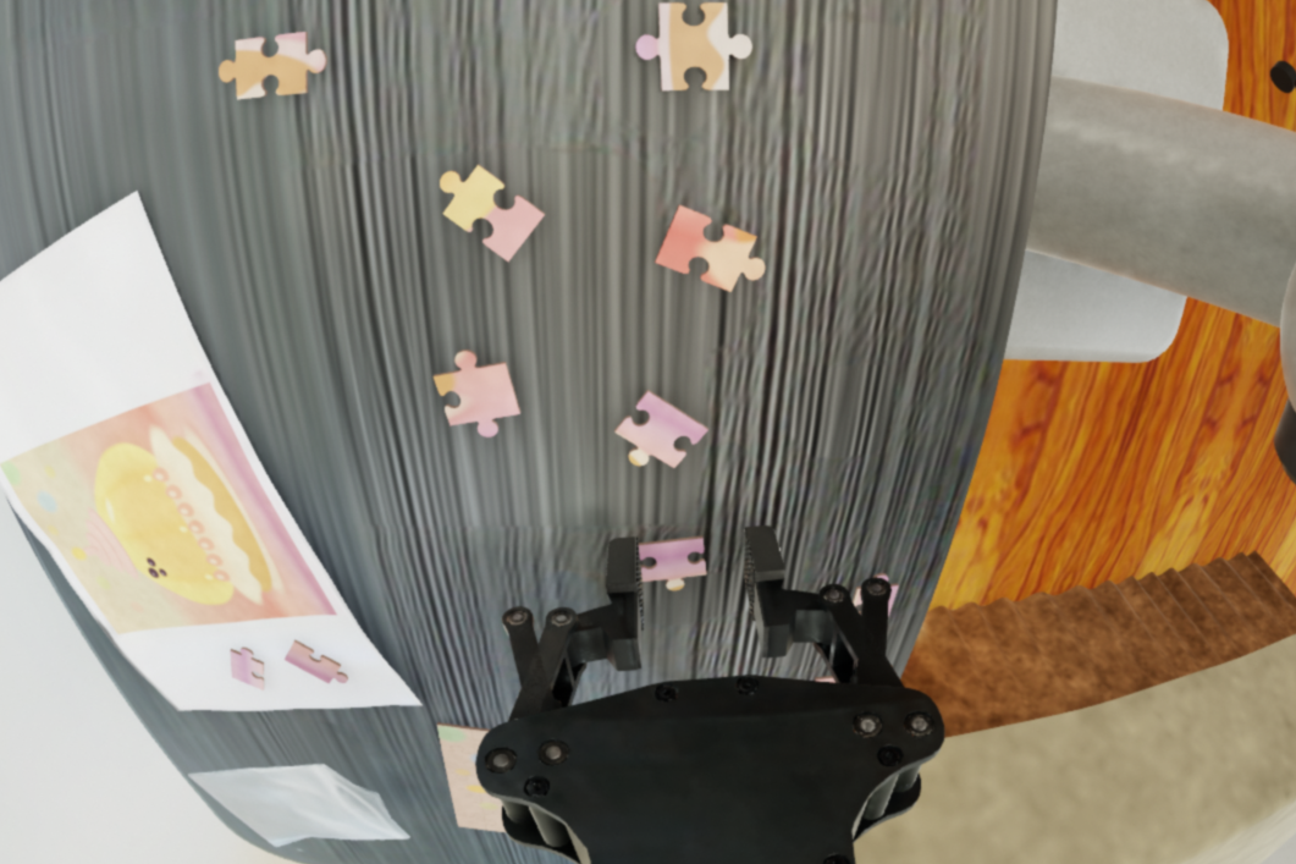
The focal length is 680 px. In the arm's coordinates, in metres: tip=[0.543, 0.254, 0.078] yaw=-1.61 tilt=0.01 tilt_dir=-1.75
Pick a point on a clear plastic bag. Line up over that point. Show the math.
Clear plastic bag: at (319, 794)
Spot straight below the gripper: (686, 505)
Gap right in the picture ≈ -0.197 m
Gap up in the picture ≈ -0.179 m
Picture right, in the arm's axes = (cos(yaw), sin(yaw)) = (cos(-1.61), sin(-1.61)) = (-0.039, -0.999)
Picture up, in the arm's axes = (-sin(yaw), cos(yaw)) = (0.999, -0.039)
Move = gap right * picture right + gap up * picture up = -0.197 * (-0.039, -0.999) + (-0.179) * (0.999, -0.039) = (-0.171, 0.204) m
Goal = tip + move = (0.543, 0.254) + (-0.171, 0.204) = (0.372, 0.458) m
Distance to move = sqrt((-0.171)^2 + 0.204^2) = 0.266 m
Lined up before moving (within 0.02 m)? 0.266 >= 0.02, so no
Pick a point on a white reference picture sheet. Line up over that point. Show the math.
White reference picture sheet: at (31, 357)
Spot straight below the gripper: (686, 505)
Gap right in the picture ≈ -0.225 m
Gap up in the picture ≈ 0.073 m
Picture right, in the arm's axes = (cos(yaw), sin(yaw)) = (cos(-1.61), sin(-1.61)) = (-0.039, -0.999)
Picture up, in the arm's axes = (-sin(yaw), cos(yaw)) = (0.999, -0.039)
Move = gap right * picture right + gap up * picture up = -0.225 * (-0.039, -0.999) + 0.073 * (0.999, -0.039) = (0.082, 0.222) m
Goal = tip + move = (0.543, 0.254) + (0.082, 0.222) = (0.625, 0.476) m
Distance to move = sqrt(0.082^2 + 0.222^2) = 0.237 m
Lined up before moving (within 0.02 m)? 0.237 >= 0.02, so no
